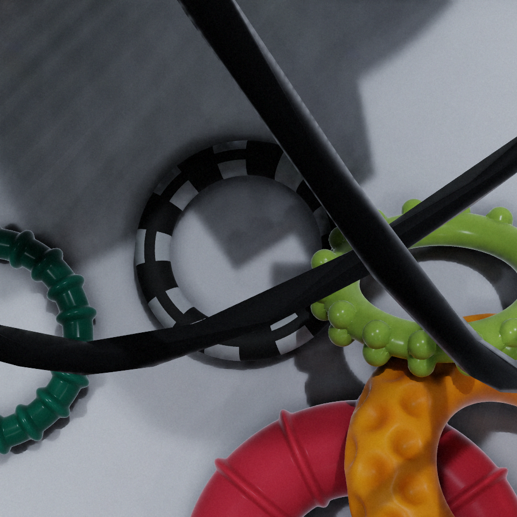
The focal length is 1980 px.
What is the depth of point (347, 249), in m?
0.517
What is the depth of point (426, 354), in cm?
48.3
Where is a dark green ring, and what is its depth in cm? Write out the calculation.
Position in the image: (58, 291)
Edges: (11, 230), (93, 332)
Size in pixels = √((93 - 11)² + (332 - 230)²) = 131 px
Actual size ≈ 3.6 cm
Distance from the camera = focal length × actual size / size in pixels = 1980 × 3.6 / 131 = 54.4 cm
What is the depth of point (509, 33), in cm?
55.0
